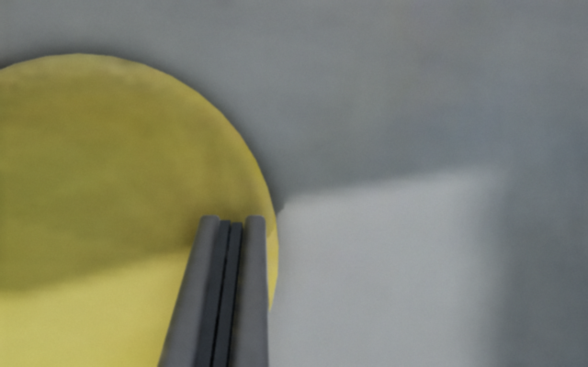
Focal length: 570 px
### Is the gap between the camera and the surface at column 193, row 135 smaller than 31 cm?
yes

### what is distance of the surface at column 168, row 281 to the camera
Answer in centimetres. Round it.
about 14 cm

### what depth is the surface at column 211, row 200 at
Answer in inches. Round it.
about 5 in

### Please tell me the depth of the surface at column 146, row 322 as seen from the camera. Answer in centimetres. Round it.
about 14 cm

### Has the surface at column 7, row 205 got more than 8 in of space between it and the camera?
no

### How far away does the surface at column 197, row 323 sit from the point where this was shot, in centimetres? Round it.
about 9 cm

